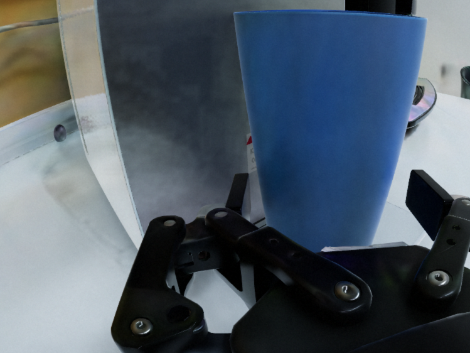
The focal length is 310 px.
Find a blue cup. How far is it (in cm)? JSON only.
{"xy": [312, 92], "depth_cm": 10.7}
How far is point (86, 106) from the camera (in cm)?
20.4
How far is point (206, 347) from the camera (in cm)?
6.6
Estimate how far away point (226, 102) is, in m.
0.177
